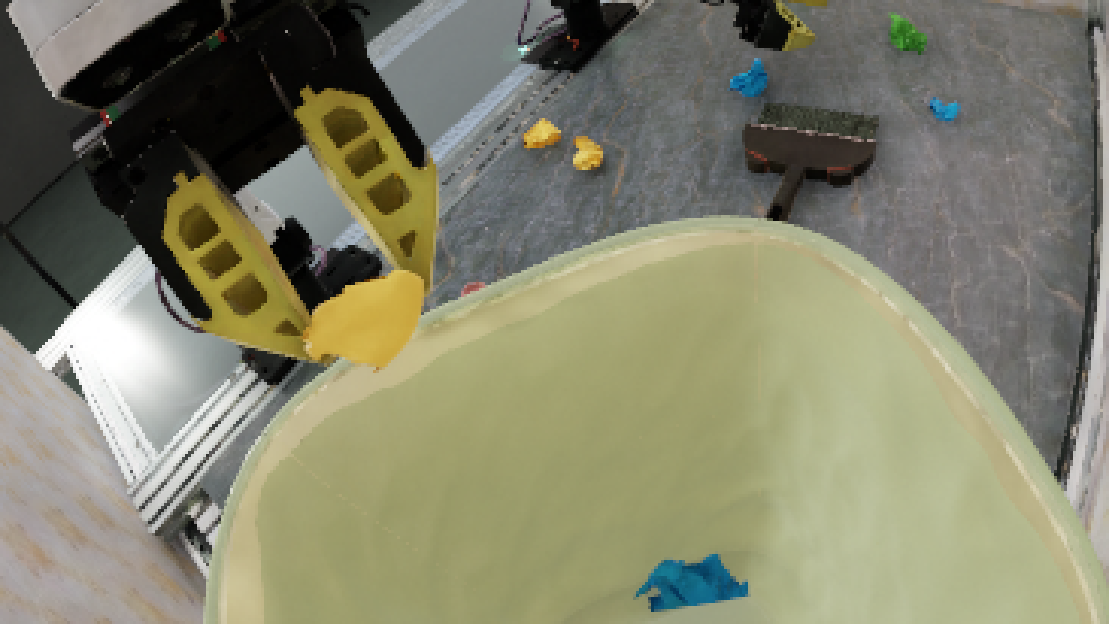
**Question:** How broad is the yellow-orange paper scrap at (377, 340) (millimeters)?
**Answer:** Maybe 30mm.

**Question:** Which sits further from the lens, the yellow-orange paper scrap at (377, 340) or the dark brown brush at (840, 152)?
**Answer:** The dark brown brush is further away.

